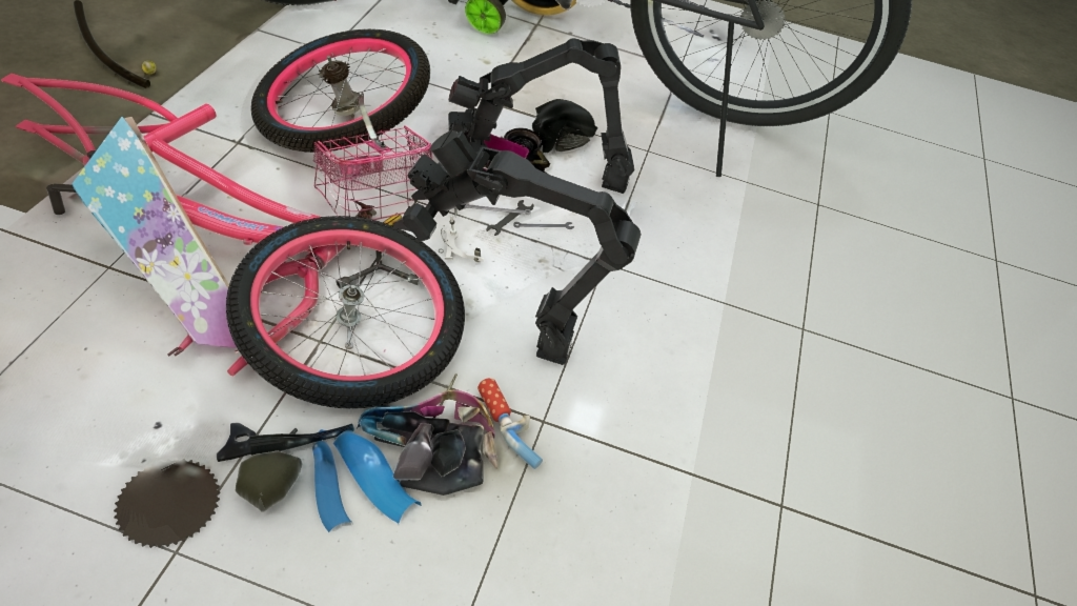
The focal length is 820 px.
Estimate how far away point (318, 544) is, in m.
1.41
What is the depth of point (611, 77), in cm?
191.3
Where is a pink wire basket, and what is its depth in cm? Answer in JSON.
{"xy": [350, 168], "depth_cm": 204.8}
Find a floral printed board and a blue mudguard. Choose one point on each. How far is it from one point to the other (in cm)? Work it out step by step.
Floral printed board: pixel (142, 222), depth ≈ 162.9 cm
Blue mudguard: pixel (326, 476), depth ≈ 147.0 cm
Difference across the image ≈ 62.1 cm
Depth difference = 162.9 − 147.0 = 15.9 cm
Straight-line distance = √(difference across the image² + depth difference²) = √(62.1² + 15.9²) = 64.1 cm
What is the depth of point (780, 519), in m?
1.58
